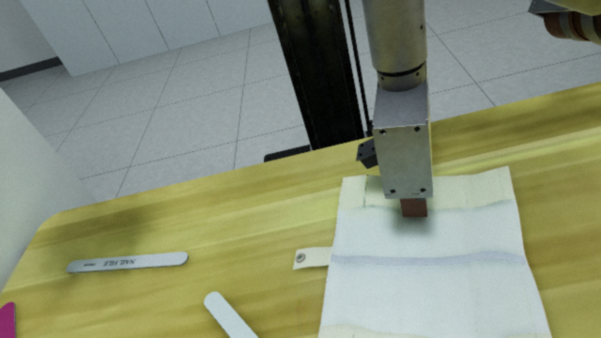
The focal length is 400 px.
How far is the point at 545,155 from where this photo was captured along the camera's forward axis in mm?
476

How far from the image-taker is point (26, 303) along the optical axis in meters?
0.505

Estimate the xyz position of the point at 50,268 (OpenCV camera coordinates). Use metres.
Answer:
(-0.342, 0.135, 0.545)

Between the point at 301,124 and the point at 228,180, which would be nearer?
the point at 228,180

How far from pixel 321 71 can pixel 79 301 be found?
0.646 m

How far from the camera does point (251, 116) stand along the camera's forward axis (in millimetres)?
2188

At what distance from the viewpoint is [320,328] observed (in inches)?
14.94

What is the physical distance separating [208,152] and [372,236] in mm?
1680

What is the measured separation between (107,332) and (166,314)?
0.226 feet

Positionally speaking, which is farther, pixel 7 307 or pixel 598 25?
pixel 7 307

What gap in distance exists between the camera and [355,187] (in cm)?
49.7

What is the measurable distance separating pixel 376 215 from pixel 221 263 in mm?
192

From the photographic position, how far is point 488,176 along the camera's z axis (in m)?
0.456

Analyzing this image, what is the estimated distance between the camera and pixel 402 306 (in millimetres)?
375

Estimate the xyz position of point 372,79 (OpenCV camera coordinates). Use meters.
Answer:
(0.390, -0.487, 2.166)

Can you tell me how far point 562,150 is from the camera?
475mm

